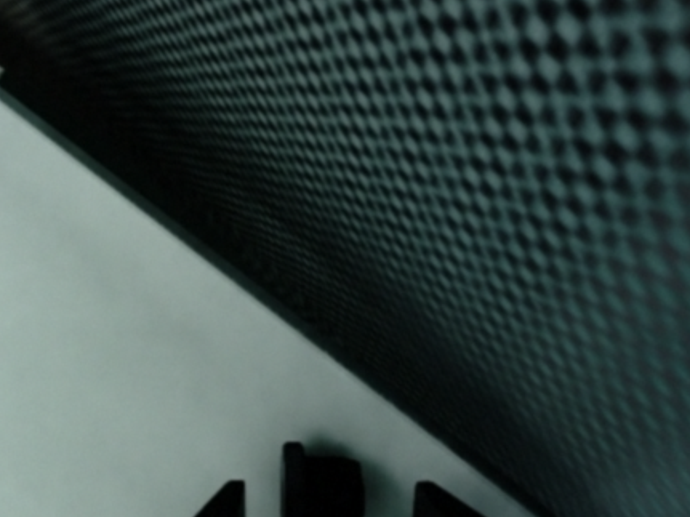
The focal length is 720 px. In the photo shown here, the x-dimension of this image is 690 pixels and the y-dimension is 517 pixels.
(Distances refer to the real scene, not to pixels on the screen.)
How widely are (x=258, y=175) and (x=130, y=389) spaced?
58mm

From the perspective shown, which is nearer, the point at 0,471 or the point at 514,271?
the point at 514,271

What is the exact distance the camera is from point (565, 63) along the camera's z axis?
0.263ft

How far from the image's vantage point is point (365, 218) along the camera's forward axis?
0.141 meters

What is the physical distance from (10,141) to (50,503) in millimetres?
83

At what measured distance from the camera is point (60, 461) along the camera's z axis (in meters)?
0.150

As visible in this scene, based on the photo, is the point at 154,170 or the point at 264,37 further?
the point at 154,170

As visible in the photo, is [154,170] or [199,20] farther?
[154,170]

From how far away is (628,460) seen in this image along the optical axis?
11.4cm

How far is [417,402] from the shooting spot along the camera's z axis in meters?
0.188

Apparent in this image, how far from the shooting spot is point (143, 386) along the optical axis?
0.488 ft

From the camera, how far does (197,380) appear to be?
0.147 m

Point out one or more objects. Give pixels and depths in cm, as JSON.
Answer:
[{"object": "black rubber stopper", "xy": [325, 487], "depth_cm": 12.5}]

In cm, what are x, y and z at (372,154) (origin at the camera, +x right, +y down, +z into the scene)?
(0.4, -1.7, 12.3)

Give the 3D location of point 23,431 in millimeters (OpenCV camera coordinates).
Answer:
(-71, 38, 152)

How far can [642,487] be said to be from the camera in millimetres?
114

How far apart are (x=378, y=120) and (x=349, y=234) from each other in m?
0.040

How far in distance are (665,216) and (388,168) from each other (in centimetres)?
5.0
